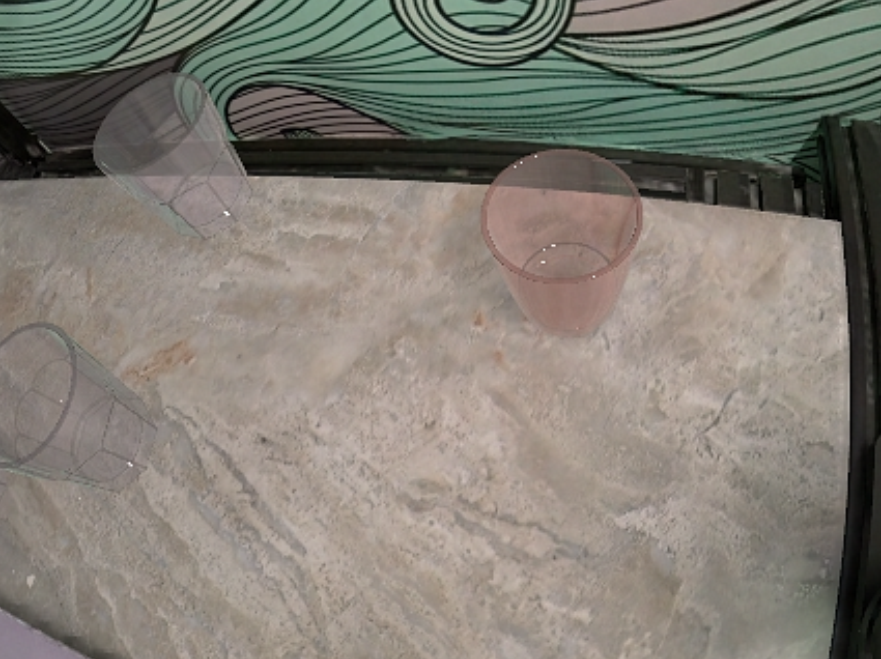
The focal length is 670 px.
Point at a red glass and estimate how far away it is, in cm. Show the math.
Position in the image: (552, 216)
Endpoints: (530, 155), (610, 314)
Span in pixels = √((610 − 530)² + (314 − 155)²) = 178 px
Physical span ≈ 8.7 cm
Depth = focal length × physical span / span in pixels = 670 × 8.7 / 178 = 32.7 cm
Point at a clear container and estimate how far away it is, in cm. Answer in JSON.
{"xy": [79, 413], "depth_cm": 31.3}
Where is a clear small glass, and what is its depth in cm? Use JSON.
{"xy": [135, 148], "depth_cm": 42.5}
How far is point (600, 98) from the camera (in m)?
0.419
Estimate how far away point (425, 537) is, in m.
0.323
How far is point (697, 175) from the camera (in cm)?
38.4
